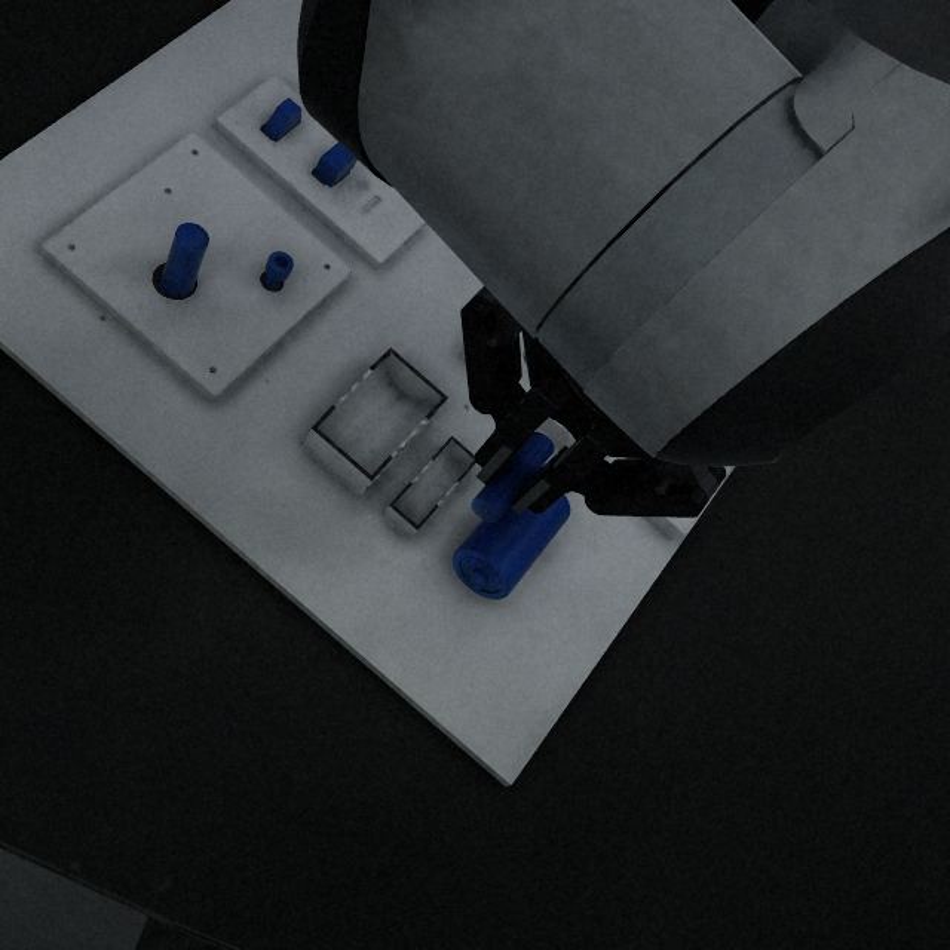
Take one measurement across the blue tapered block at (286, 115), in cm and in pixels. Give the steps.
Actual span ≈ 2.2 cm
Edge pixels: (268, 134), (297, 105)
Span in the image = √((297 - 268)² + (134 - 105)²) = 41 px
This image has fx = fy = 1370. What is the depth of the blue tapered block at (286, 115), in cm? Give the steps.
Depth = focal length · actual span / span in the image = 1370 · 2.2 / 41 = 73.5 cm
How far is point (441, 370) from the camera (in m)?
0.723
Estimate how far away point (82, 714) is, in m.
0.586
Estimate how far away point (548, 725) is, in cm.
66.0
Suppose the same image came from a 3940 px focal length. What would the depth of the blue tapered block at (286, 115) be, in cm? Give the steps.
Depth = focal length · actual span / span in the image = 3940 · 2.2 / 41 = 211.4 cm
